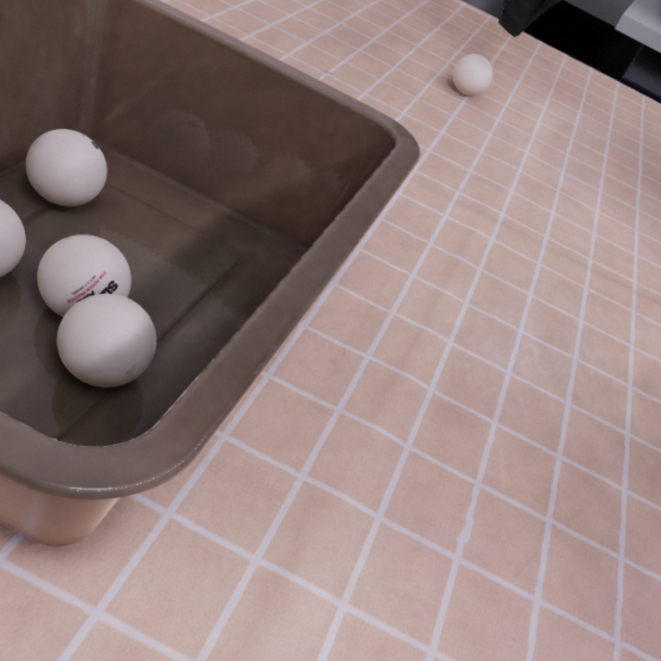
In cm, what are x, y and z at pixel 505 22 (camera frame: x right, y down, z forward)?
(16.1, -28.1, 66.8)

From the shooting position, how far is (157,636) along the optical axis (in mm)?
259

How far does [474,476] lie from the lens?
363 millimetres

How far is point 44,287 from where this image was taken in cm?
33.1

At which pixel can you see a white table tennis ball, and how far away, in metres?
[476, 79], 0.732 metres

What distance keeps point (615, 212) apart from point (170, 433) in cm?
56.4

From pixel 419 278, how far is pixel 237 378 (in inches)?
10.36

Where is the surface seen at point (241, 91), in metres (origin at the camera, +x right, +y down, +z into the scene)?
(-0.051, -0.138, 0.430)

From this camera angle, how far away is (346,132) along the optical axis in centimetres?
42.0

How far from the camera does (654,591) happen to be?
34.4 centimetres

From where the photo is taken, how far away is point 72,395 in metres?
0.320

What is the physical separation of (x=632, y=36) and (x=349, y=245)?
1.310 meters

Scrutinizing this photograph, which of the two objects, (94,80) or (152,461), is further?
(94,80)

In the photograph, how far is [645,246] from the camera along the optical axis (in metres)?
0.632

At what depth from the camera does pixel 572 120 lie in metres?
0.812

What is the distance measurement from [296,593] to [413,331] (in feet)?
0.621

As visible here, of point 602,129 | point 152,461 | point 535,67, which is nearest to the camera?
point 152,461

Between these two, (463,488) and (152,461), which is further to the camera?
(463,488)
